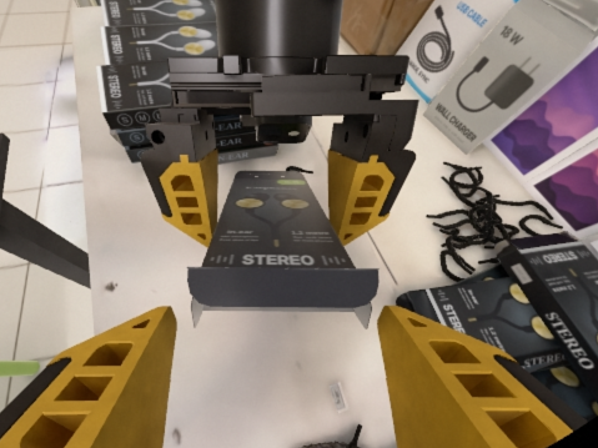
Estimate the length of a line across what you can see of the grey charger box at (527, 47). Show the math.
Actual size ≈ 9.4 cm
Edge pixels: (502, 19), (555, 77)
Apparent size = √((555 − 502)² + (77 − 19)²) = 79 px
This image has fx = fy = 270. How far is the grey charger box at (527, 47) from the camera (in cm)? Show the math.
Distance from the camera = focal length × actual size / apparent size = 270 × 9.4 / 79 = 32.1 cm
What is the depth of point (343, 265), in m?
0.123
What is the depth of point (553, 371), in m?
0.255
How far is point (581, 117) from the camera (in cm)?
29.8
